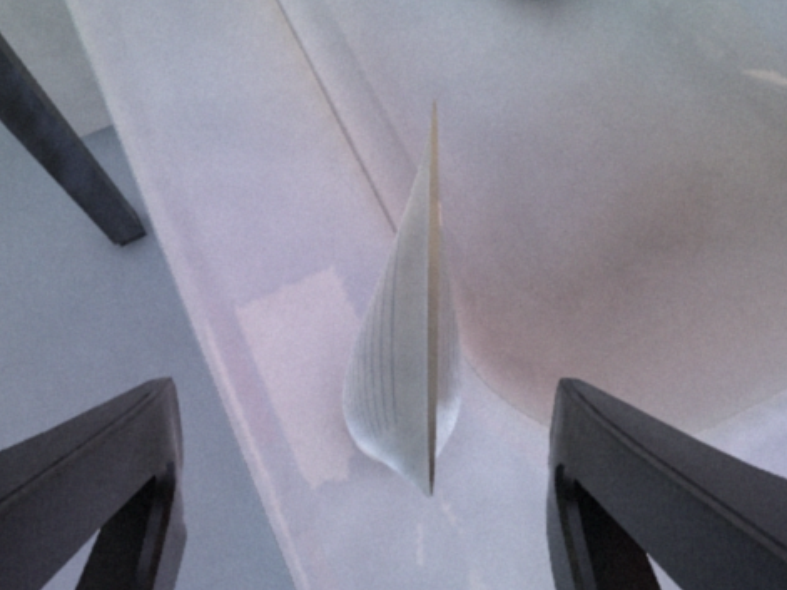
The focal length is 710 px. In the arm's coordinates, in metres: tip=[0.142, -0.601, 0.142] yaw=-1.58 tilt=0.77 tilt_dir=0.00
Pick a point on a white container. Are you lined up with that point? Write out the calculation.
White container: pixel (408, 333)
Going straight down, the gripper lands at: (363, 469)
Gap right in the image ≈ 0.007 m
Gap up in the image ≈ 0.012 m
Image right, in the arm's axes = (cos(yaw), sin(yaw)) = (cos(-1.58), sin(-1.58)) = (-0.009, -1.000)
Image up, in the arm's axes = (-sin(yaw), cos(yaw)) = (1.000, -0.009)
Move = gap right · image right + gap up · image up = 0.007 · (-0.009, -1.000) + 0.012 · (1.000, -0.009) = (0.012, -0.007) m
New position = tip + move = (0.142, -0.601) + (0.012, -0.007) = (0.154, -0.608) m
Distance to move = √(0.012² + (-0.007)²) = 0.014 m
Lined up (within 0.02 m)? 0.014 < 0.02, so yes
